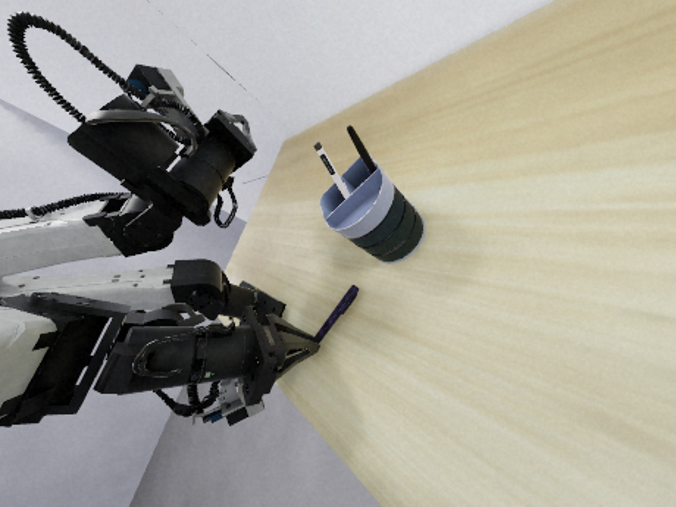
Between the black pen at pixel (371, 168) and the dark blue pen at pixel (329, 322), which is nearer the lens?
the black pen

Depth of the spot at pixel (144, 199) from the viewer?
11 inches

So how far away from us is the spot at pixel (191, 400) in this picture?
10 inches

